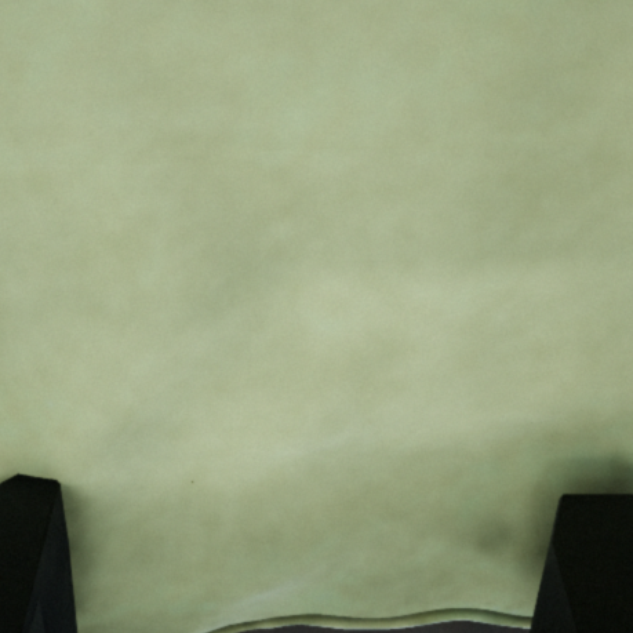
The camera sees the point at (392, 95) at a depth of ten centimetres.
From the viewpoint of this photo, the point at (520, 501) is fourteen centimetres away.
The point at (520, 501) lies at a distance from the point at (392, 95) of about five centimetres.
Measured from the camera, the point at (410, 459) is thirteen centimetres away.
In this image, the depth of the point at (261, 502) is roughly thirteen centimetres.
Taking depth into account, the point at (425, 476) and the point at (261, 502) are two centimetres apart.
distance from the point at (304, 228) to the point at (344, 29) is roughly two centimetres
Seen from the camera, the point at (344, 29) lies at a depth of ten centimetres.
